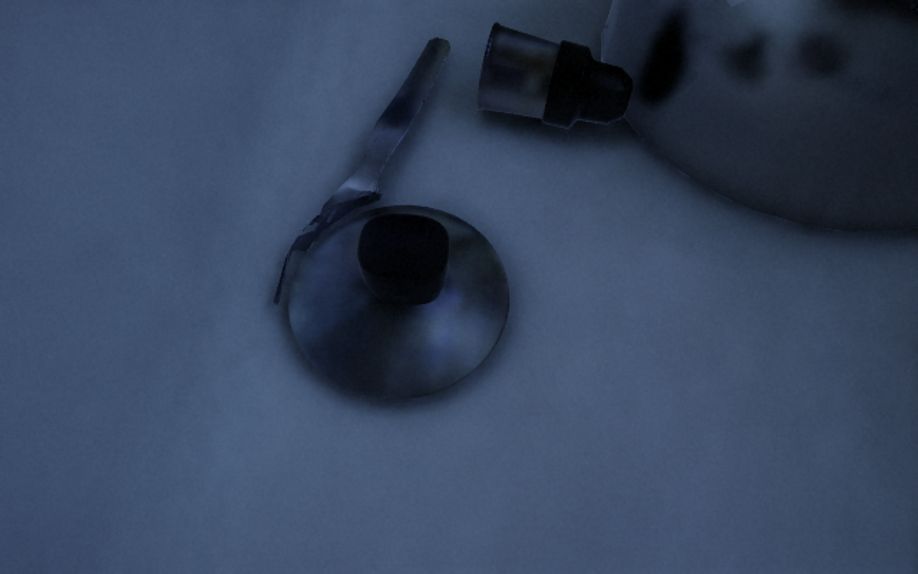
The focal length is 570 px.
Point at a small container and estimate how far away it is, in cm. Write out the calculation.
Position in the image: (528, 71)
Edges: (482, 65), (630, 97)
Span in the image = sqrt((630 - 482)^2 + (97 - 65)^2) = 151 px
Real span: about 6.2 cm
Distance = focal length * real span / span in the image = 570 * 6.2 / 151 = 23.4 cm
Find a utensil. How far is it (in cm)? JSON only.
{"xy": [355, 194], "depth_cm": 22.0}
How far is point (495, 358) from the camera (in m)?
0.197
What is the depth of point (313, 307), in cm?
19.2
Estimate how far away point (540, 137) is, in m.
0.251
